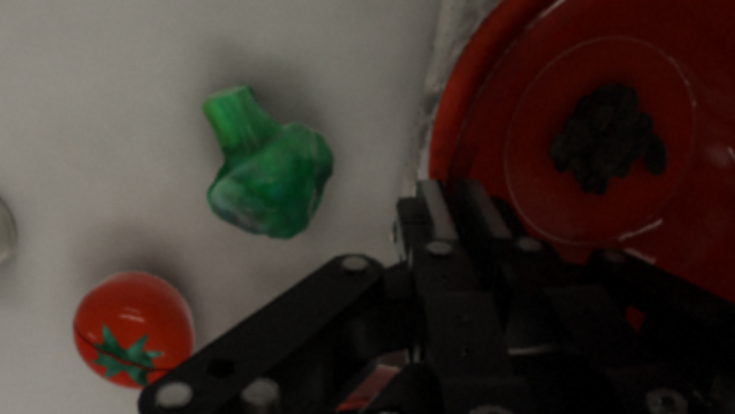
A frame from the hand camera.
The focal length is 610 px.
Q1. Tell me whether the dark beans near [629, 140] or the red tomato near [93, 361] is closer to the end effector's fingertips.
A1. The dark beans sits closer.

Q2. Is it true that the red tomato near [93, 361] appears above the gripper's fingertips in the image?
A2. No.

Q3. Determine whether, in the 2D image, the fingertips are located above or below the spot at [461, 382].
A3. The fingertips appear above the spot at [461, 382] in the 2D image.

